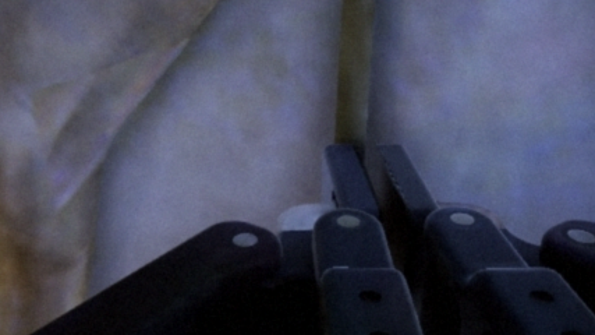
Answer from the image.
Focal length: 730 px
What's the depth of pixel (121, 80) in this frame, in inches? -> 5.8
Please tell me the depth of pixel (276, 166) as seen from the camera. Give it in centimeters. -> 18.5
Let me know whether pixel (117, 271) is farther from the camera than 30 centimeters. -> No
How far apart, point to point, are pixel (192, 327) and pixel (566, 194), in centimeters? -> 11.0
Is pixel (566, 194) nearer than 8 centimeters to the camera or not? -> No
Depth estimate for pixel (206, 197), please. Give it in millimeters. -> 189
